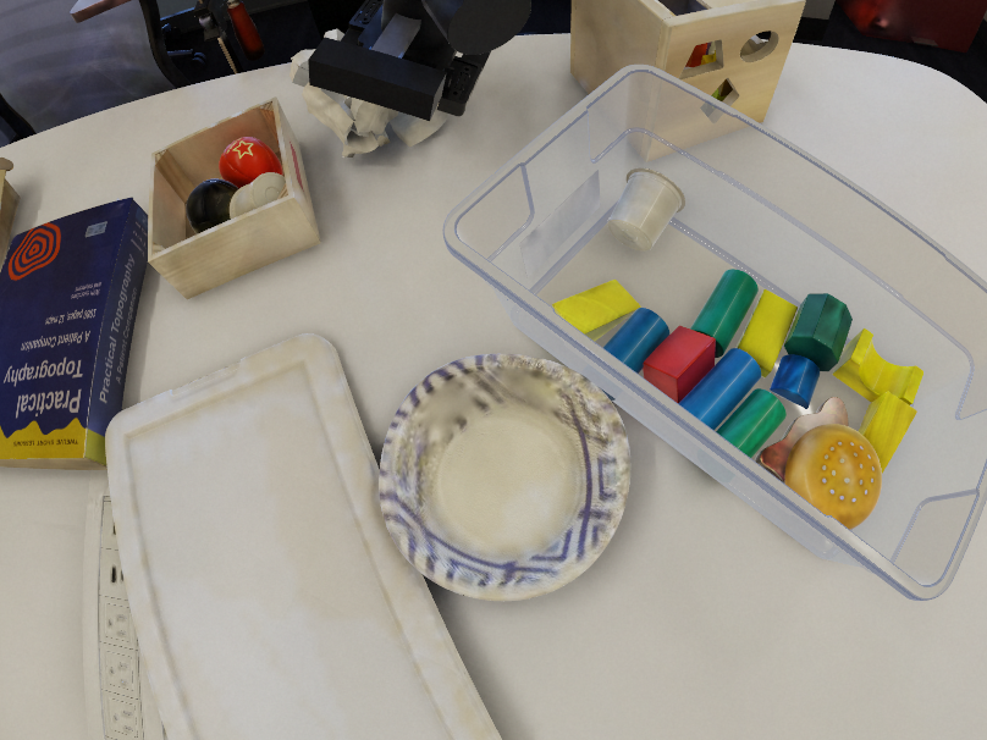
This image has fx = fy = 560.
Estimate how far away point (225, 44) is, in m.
0.532
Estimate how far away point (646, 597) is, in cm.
30.9
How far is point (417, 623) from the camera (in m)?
0.282
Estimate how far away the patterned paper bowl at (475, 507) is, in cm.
32.2
